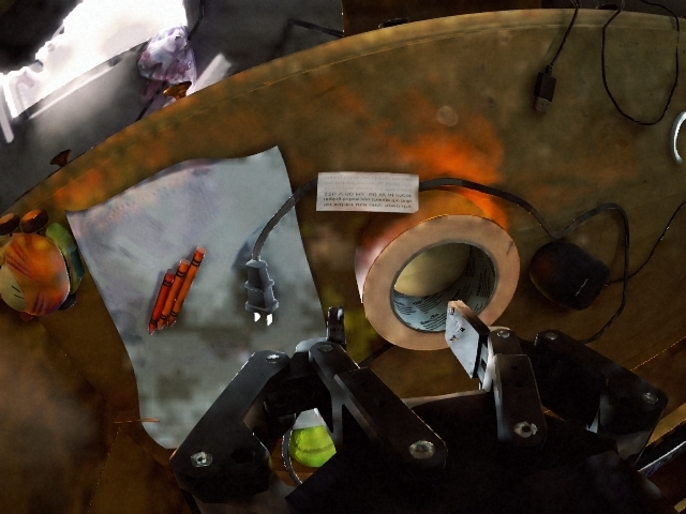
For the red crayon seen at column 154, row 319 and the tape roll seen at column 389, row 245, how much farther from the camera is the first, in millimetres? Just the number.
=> 65
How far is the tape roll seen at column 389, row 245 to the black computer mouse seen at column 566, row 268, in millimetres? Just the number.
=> 173
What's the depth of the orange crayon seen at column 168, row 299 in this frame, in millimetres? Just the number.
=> 273
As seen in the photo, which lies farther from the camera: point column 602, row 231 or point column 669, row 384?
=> point column 669, row 384
